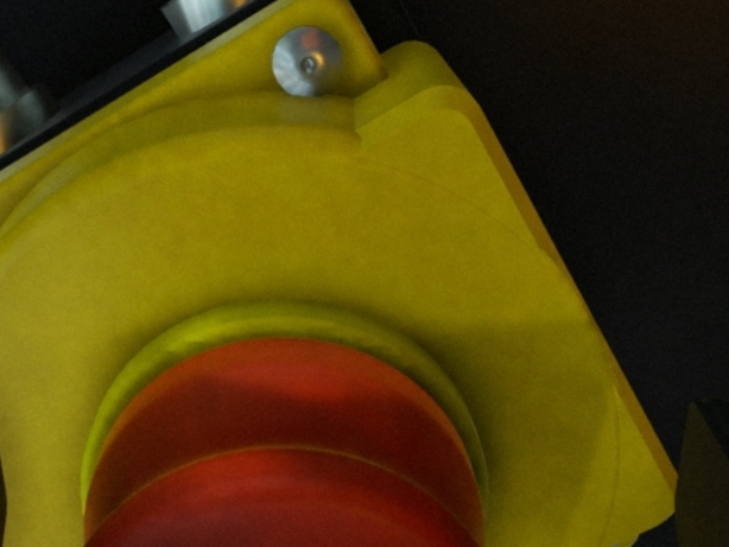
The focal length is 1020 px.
In camera coordinates, the spot at [113, 102] has a depth of 11.5 cm.
The distance separating the spot at [270, 204] and the spot at [274, 373] is roughly 1.7 cm.
The depth of the spot at [68, 469] is 10.5 cm.
The z-distance from the camera to the spot at [583, 459] is 10.8 cm.
The 3D distance between the spot at [113, 102] and the spot at [68, 469] comes to 4.1 cm.
From where the picture was taken, the spot at [270, 204] is about 9.6 cm away.
